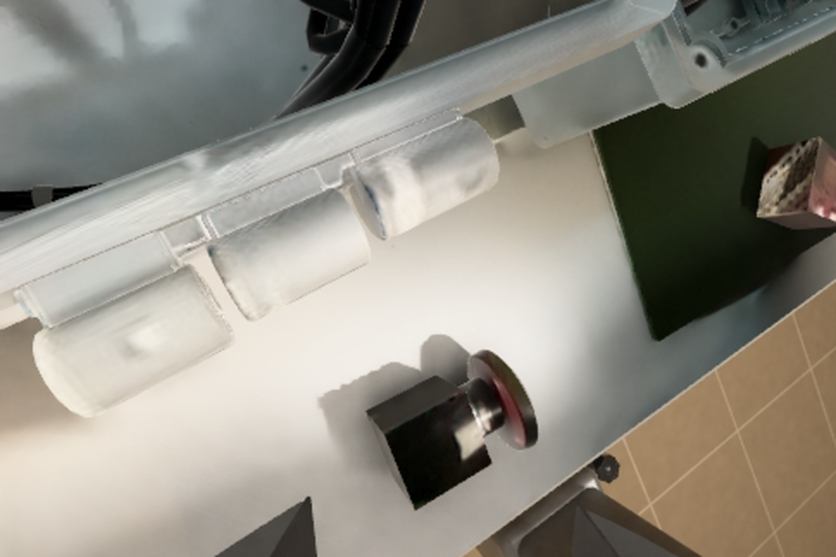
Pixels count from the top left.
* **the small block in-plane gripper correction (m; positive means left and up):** (-0.171, 0.034)
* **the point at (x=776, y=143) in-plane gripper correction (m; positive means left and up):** (-0.176, 0.053)
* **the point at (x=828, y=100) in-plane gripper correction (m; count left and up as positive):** (-0.216, 0.075)
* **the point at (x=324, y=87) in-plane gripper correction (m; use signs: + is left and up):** (0.019, 0.072)
